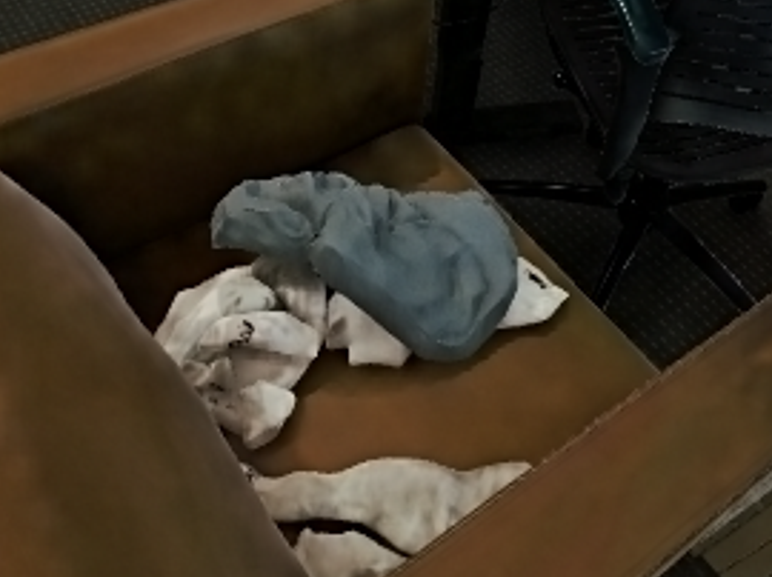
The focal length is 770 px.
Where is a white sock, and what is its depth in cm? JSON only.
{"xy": [370, 338], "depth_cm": 86.8}
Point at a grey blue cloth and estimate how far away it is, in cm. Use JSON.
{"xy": [456, 247], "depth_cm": 91.3}
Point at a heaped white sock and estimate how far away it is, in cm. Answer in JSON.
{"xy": [255, 295], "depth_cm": 86.6}
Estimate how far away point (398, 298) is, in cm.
84.5
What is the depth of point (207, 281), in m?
0.918
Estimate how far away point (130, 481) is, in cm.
48.0
